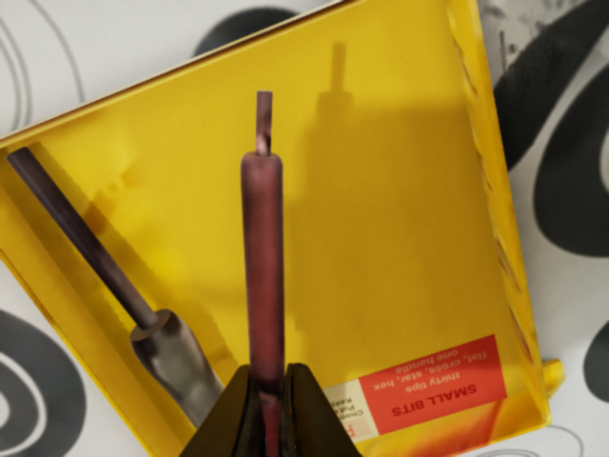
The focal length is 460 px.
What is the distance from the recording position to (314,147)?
101 mm

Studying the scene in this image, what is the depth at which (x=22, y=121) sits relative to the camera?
9.7 centimetres

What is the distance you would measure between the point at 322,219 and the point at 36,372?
0.090 metres

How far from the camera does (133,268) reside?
0.365 feet

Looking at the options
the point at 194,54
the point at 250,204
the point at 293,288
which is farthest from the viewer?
the point at 293,288

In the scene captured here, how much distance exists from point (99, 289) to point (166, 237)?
2.3 centimetres

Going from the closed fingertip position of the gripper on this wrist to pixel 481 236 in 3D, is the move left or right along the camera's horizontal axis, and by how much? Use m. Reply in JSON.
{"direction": "right", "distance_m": 0.051}

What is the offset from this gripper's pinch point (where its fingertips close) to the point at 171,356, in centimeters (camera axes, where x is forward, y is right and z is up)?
(1.1, -2.4, 0.4)

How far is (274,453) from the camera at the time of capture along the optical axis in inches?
3.69

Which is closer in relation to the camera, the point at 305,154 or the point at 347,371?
the point at 305,154

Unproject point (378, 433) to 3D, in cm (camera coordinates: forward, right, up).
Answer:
(14.2, 2.3, -6.3)

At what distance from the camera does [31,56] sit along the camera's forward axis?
0.301 feet

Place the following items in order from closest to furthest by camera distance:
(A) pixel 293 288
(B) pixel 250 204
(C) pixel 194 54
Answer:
(B) pixel 250 204, (C) pixel 194 54, (A) pixel 293 288

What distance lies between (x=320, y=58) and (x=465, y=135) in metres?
0.036

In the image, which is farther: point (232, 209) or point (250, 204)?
point (232, 209)

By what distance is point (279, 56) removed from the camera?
0.303 ft

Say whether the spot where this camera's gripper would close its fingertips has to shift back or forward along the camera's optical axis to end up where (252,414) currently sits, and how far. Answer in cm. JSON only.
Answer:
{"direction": "back", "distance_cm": 2.3}

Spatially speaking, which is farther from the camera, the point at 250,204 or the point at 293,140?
the point at 293,140

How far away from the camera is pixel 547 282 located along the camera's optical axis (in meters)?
0.124

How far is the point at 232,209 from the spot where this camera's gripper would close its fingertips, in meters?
0.041

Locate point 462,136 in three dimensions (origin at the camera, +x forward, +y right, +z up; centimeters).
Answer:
(10.2, 3.5, 2.0)

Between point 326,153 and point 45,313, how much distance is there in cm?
7.1

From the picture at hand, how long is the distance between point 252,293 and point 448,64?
0.062 m

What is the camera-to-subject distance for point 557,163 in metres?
0.109

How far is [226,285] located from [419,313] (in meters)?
0.051

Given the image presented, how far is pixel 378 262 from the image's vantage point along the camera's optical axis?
115mm

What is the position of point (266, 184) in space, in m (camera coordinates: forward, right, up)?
(0.070, -0.006, 0.007)
